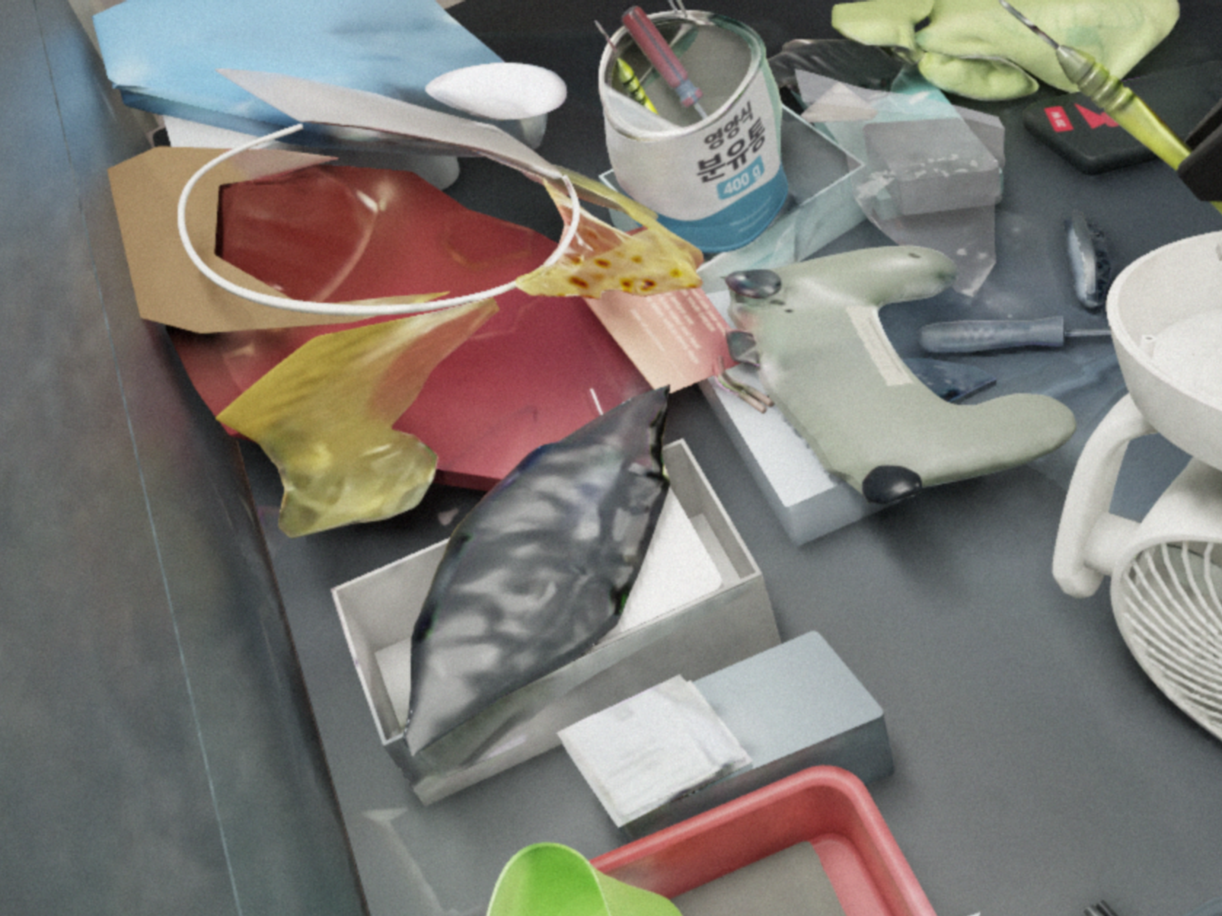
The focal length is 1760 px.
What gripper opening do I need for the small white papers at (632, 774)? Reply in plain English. Approximately 6.3 centimeters.
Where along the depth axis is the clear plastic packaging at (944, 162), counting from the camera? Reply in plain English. Approximately 97.6 centimeters.
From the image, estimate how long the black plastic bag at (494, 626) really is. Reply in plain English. It's about 17.8 centimeters long.
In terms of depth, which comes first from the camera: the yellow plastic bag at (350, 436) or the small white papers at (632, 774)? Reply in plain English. The small white papers, it seems.
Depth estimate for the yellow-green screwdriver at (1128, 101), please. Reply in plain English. The camera is 54.4 centimeters from the yellow-green screwdriver at (1128, 101).
